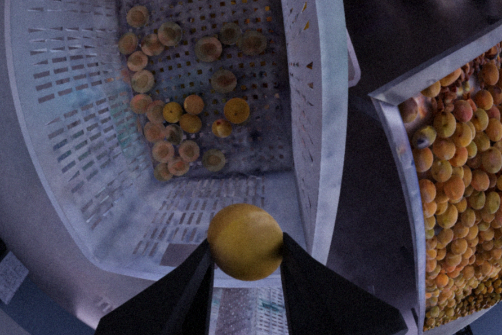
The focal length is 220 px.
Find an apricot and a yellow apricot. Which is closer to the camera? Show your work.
Apricot: at (234, 114), depth ≈ 35.4 cm
Yellow apricot: at (232, 239), depth ≈ 9.1 cm
Depths: 9.1 < 35.4
Closer to the camera: yellow apricot
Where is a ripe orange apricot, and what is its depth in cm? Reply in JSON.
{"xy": [453, 185], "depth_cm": 25.6}
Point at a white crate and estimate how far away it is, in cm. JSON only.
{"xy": [285, 197], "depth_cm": 38.1}
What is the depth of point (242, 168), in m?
0.47
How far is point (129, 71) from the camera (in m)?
0.38
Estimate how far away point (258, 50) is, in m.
0.34
